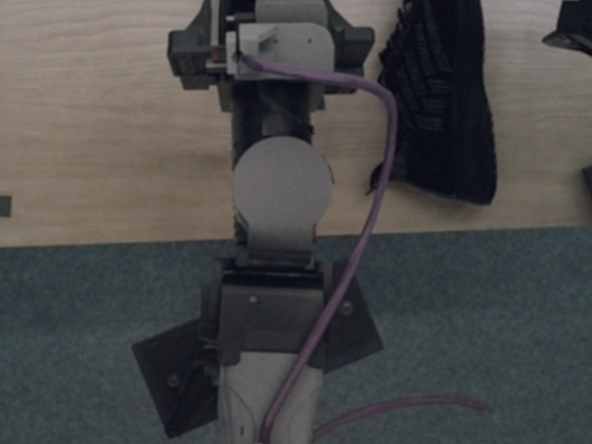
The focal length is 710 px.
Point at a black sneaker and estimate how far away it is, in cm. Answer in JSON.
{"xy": [455, 161], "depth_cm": 63.3}
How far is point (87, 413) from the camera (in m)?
1.316
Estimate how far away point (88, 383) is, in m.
1.315
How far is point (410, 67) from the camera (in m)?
0.650
